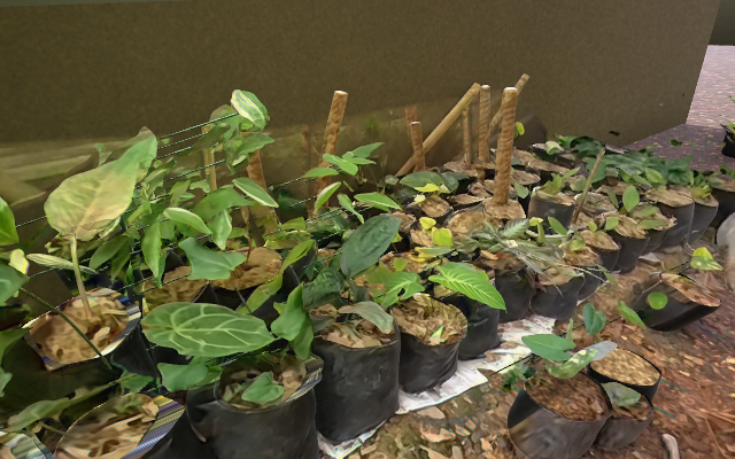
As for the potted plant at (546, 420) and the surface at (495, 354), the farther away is the surface at (495, 354).
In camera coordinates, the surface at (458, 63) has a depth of one thousand two hundred fifty-five millimetres.
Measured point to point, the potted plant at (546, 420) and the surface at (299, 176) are seven hundred ten millimetres apart.
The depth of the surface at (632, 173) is one thousand one hundred ninety-four millimetres.
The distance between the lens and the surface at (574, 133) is one thousand seven hundred eighty-one millimetres.
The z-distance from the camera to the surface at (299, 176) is one thousand thirty-nine millimetres.
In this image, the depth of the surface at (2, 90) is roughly six hundred seventy-seven millimetres.
